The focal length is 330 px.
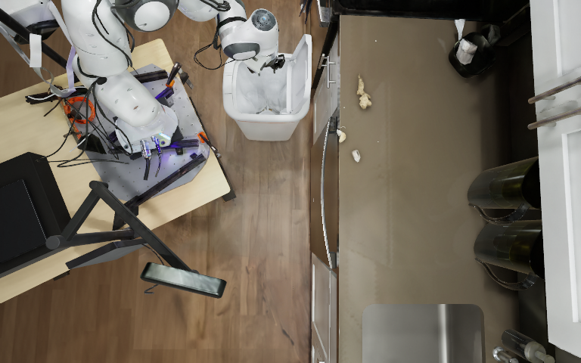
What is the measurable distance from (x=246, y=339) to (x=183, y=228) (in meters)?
0.750

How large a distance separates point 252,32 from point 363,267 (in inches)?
31.72

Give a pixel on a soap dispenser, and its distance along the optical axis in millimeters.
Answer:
(531, 345), 967 millimeters

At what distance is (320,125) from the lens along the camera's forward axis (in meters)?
1.634

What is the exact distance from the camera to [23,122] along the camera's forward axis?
1.241 metres

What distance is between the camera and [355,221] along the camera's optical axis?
1.087 metres

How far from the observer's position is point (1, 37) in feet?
6.517

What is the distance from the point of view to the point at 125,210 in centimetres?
79.0

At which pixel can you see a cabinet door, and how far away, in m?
[318, 309], 1.596 m

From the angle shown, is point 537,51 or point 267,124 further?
point 267,124

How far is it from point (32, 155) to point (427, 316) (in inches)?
62.64

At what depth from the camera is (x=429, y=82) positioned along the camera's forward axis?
3.764 feet

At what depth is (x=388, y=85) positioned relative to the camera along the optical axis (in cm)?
113.8

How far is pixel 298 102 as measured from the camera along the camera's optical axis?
1.402 m

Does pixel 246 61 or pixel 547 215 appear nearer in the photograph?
pixel 547 215

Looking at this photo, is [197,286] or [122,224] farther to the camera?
[122,224]

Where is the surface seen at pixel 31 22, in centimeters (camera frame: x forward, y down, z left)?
(101.2, -49.5, 80.6)

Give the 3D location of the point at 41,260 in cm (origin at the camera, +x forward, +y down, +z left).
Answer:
(119.2, 28.9, 91.3)

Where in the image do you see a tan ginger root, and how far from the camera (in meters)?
[367,102], 1.104 meters

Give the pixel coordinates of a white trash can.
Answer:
(277, 130)

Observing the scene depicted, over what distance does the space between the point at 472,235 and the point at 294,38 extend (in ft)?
5.235
